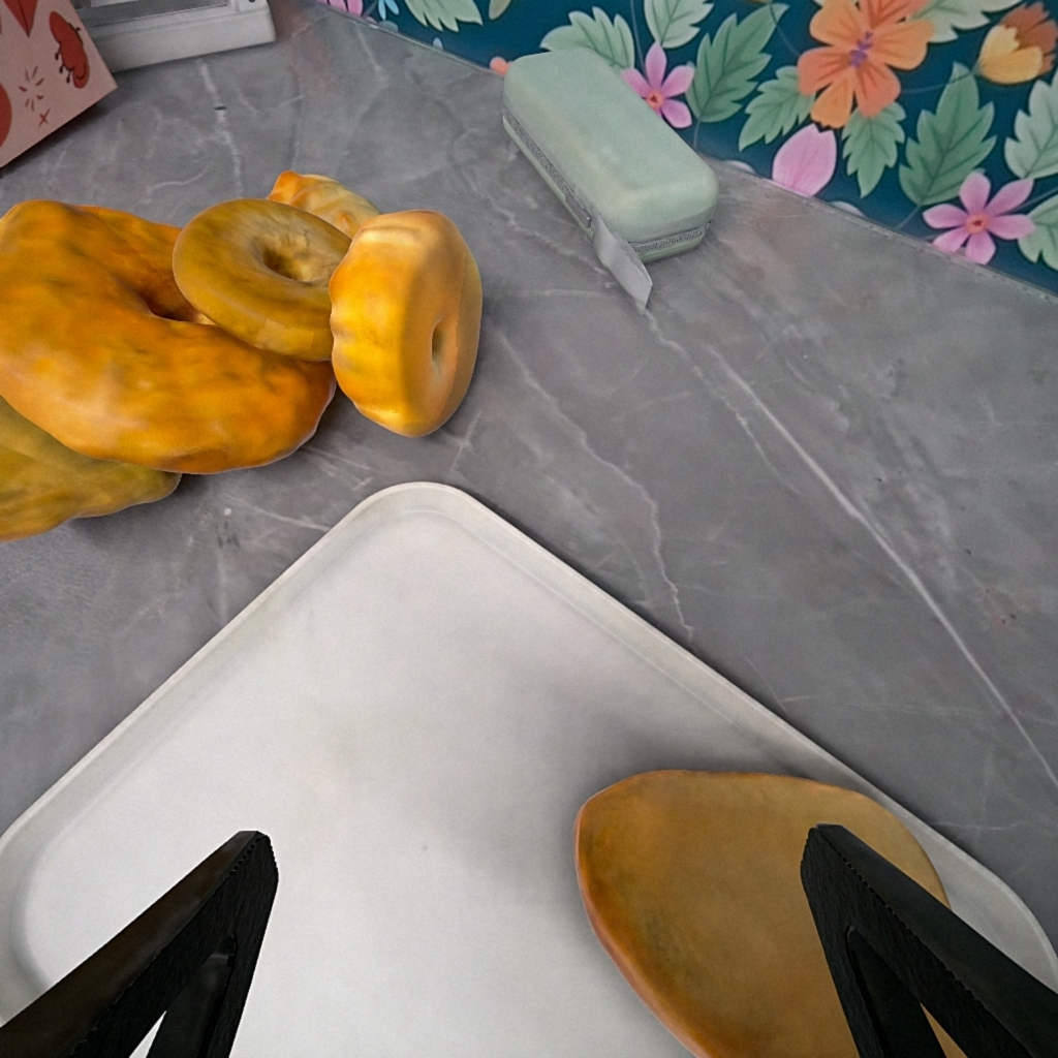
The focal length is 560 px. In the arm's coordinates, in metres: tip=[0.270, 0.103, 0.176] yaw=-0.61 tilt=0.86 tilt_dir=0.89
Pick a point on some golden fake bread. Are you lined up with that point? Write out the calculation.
Golden fake bread: pixel (419, 322)
Going straight down, the gripper lands at: (510, 832)
Offset right in the picture ≈ -0.040 m
Offset up in the picture ≈ 0.181 m
Picture right, in the arm's axes = (cos(yaw), sin(yaw)) = (cos(-0.61), sin(-0.61)) = (0.820, -0.573)
Picture up, in the arm's axes = (-sin(yaw), cos(yaw)) = (0.573, 0.820)
Move = offset right × picture right + offset up × picture up = -0.040 × (0.820, -0.573) + 0.181 × (0.573, 0.820) = (0.071, 0.171) m
Target = tip + move = (0.270, 0.103) + (0.071, 0.171) = (0.341, 0.274) m
Distance to move = √(0.071² + 0.171²) = 0.185 m
Lined up (within 0.02 m)? 0.185 ≥ 0.02, so no
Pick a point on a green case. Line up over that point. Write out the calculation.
Green case: pixel (571, 128)
Going straight down, the gripper lands at: (510, 832)
Offset right in the picture ≈ 0.033 m
Offset up in the picture ≈ 0.370 m
Picture right, in the arm's axes = (cos(yaw), sin(yaw)) = (cos(-0.61), sin(-0.61)) = (0.820, -0.573)
Picture up, in the arm's axes = (-sin(yaw), cos(yaw)) = (0.573, 0.820)
Move = offset right × picture right + offset up × picture up = 0.033 × (0.820, -0.573) + 0.370 × (0.573, 0.820) = (0.239, 0.284) m
Target = tip + move = (0.270, 0.103) + (0.239, 0.284) = (0.509, 0.387) m
Distance to move = √(0.239² + 0.284²) = 0.371 m
Lined up already (within 0.02 m)? 0.371 ≥ 0.02, so no
